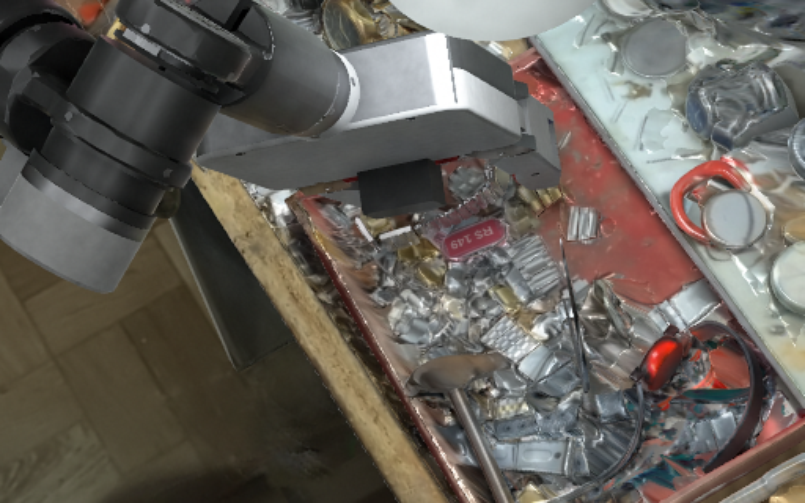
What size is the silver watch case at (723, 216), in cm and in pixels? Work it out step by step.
True size ≈ 5.4 cm
Opposite edges: (689, 171), (745, 246)
Apparent size = √((745 - 689)² + (246 - 171)²) = 94 px
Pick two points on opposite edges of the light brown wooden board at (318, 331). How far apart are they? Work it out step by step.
True size ≈ 2.5 cm
Opposite edges: (298, 344), (333, 322)
Apparent size = √((333 - 298)² + (344 - 322)²) = 41 px
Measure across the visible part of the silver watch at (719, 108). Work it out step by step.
True size ≈ 6.3 cm
Opposite edges: (682, 125), (782, 80)
Apparent size = √((782 - 682)² + (125 - 80)²) = 110 px
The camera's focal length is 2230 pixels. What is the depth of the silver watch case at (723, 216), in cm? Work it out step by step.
Depth = focal length · true size / apparent size = 2230 · 5.4 / 94 = 128.1 cm
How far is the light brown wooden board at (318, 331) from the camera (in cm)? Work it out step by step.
Depth = focal length · true size / apparent size = 2230 · 2.5 / 41 = 136.0 cm
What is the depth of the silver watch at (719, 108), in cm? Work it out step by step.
Depth = focal length · true size / apparent size = 2230 · 6.3 / 110 = 127.7 cm
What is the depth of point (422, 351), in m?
1.339
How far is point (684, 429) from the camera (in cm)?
128.2
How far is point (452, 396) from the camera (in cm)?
130.3
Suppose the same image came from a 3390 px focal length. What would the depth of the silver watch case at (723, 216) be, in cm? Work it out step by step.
Depth = focal length · true size / apparent size = 3390 · 5.4 / 94 = 194.7 cm
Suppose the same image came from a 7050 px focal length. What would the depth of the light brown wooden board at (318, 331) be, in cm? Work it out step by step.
Depth = focal length · true size / apparent size = 7050 · 2.5 / 41 = 429.9 cm
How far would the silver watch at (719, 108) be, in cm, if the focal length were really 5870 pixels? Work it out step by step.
Depth = focal length · true size / apparent size = 5870 · 6.3 / 110 = 336.2 cm
